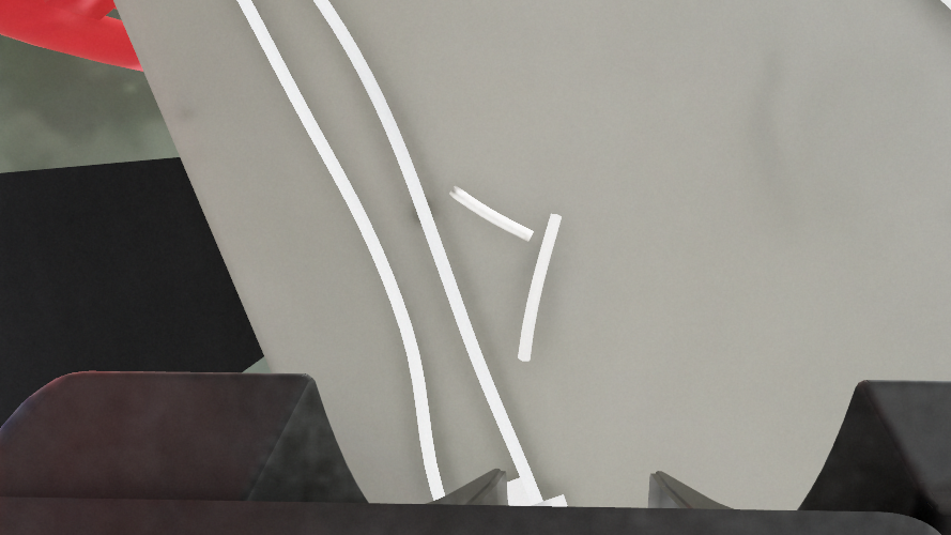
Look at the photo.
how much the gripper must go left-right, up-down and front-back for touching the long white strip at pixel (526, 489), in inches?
0.6 inches left, 3.3 inches down and 2.7 inches forward.
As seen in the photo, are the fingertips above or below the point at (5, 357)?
The fingertips appear below the point at (5, 357) in the photo.
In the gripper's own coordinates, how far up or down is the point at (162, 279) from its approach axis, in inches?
In the gripper frame, the vertical correction needed to align with the point at (162, 279) is 4.5 inches down.
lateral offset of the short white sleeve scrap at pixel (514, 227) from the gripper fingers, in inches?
For the short white sleeve scrap at pixel (514, 227): 0.8 inches left.
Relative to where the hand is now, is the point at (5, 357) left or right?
My answer: left.
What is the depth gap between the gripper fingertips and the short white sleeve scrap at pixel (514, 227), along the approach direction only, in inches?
4.3 inches.
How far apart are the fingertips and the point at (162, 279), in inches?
13.4 inches.
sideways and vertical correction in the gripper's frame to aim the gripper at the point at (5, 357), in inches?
The in-plane displacement from the gripper axis to the point at (5, 357) amounts to 9.0 inches left and 3.0 inches down.
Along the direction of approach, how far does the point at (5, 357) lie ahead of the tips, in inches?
About 4.7 inches.
